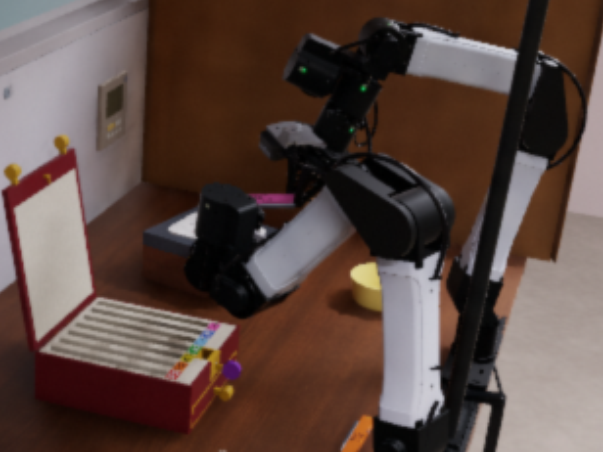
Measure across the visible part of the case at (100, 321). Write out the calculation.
True span ≈ 37.3 cm
Opposite edges: (6, 218), (195, 424)
Span in pixels = √((195 - 6)² + (424 - 218)²) = 280 px
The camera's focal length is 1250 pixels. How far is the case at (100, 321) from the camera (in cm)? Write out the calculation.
Depth = focal length · true span / span in pixels = 1250 · 37.3 / 280 = 166.5 cm
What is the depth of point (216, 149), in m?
2.52
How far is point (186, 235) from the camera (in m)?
2.12
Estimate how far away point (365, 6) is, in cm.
229.6
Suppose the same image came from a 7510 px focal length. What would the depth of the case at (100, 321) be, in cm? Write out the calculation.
Depth = focal length · true span / span in pixels = 7510 · 37.3 / 280 = 1000.4 cm
